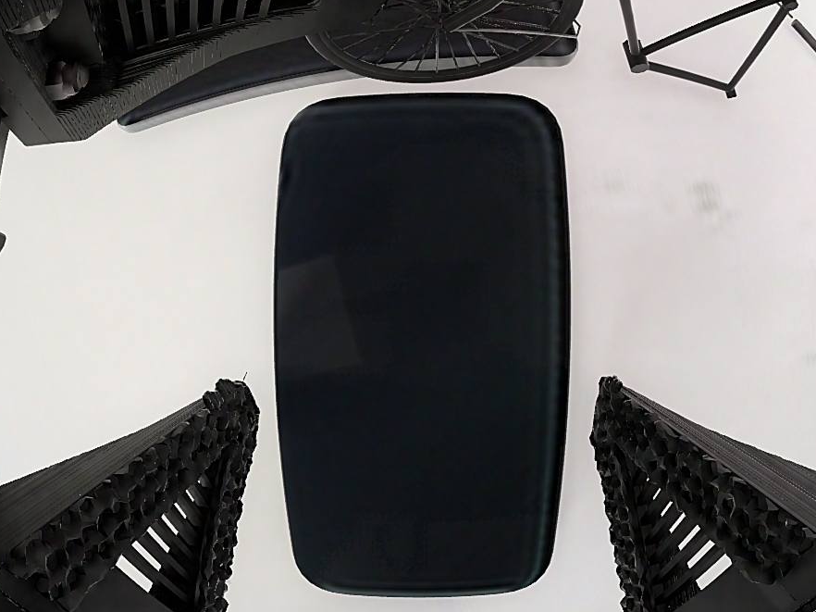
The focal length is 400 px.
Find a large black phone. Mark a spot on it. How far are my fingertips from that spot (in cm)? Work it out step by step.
Where the fingertips would meet: at (422, 405), depth ≈ 9.9 cm
Large black phone: at (421, 415), depth ≈ 10.0 cm
Ahead = object depth - fingertip depth = 10.0 - 9.9 = 0.1 cm
Right of the fingertips ≈ 0.0 cm
Down from the fingertips ≈ 0.3 cm
Straight-line distance = √(ahead² + right² + down²) = √(0.1² + 0.0² + 0.3²) = 0.3 cm
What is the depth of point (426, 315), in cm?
10.1
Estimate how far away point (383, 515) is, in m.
0.099
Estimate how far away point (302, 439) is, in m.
0.100
